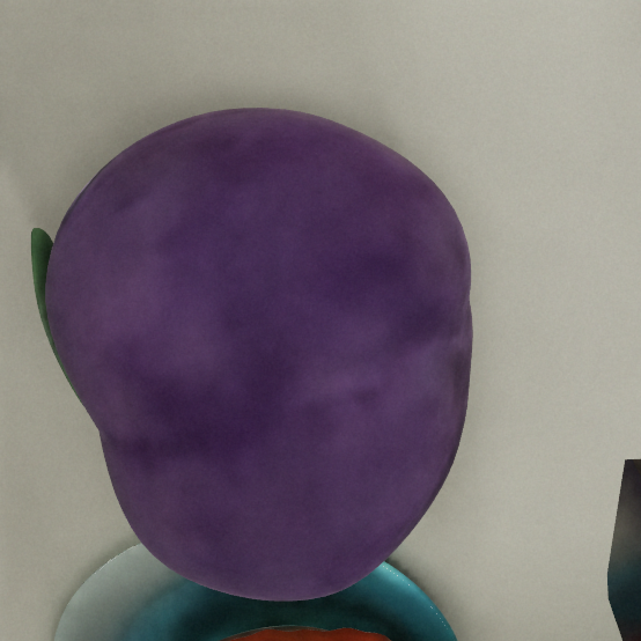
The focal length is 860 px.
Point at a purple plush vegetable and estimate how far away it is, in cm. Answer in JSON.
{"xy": [227, 421], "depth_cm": 12.1}
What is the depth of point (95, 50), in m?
0.158
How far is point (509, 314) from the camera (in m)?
0.181
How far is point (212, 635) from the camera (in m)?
0.220
